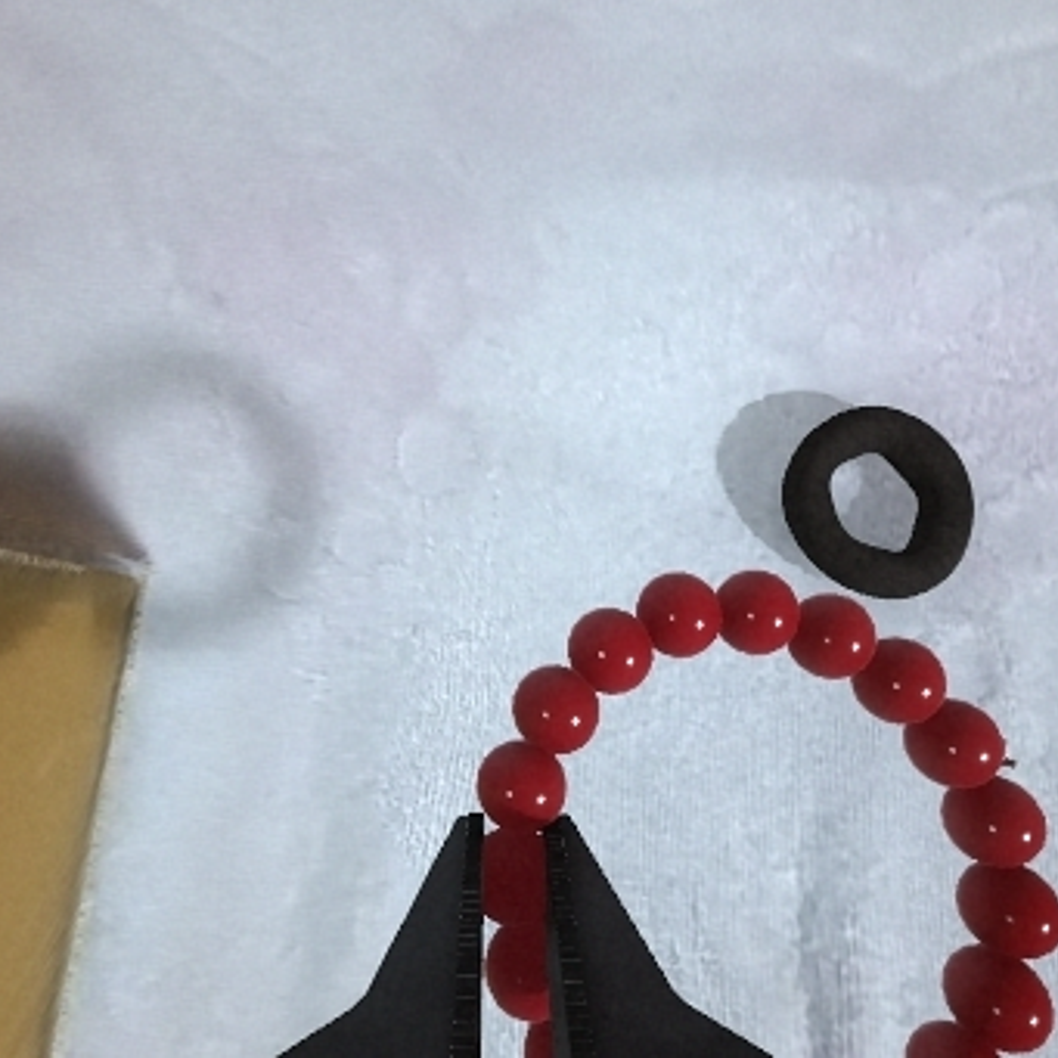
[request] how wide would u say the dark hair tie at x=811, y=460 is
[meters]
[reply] I'd put it at 0.047m.
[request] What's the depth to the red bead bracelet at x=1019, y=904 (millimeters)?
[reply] Close to 77mm.
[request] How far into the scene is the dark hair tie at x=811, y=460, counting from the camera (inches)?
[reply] About 7.1in from the camera.
